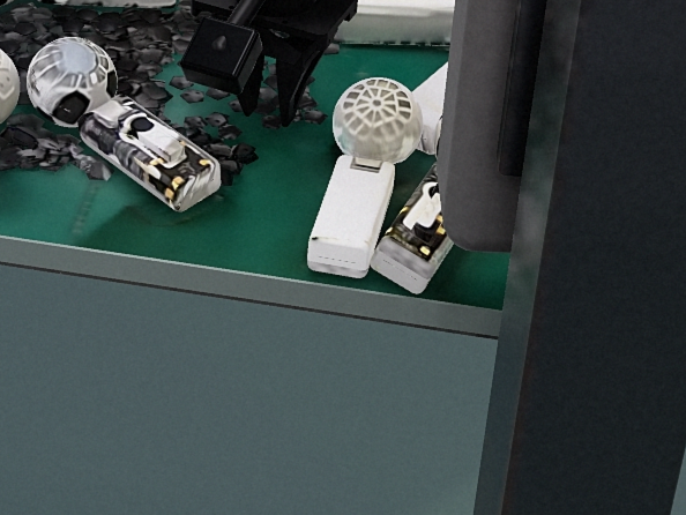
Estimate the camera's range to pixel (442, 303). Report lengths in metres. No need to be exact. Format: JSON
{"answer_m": 1.4}
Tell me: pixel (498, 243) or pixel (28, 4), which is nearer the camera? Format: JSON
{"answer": "pixel (498, 243)"}
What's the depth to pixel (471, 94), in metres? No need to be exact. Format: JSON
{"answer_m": 1.2}
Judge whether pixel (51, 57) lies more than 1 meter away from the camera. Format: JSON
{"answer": true}
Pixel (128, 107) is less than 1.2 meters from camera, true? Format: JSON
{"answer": false}
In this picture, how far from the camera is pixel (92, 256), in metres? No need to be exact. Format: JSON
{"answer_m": 1.4}
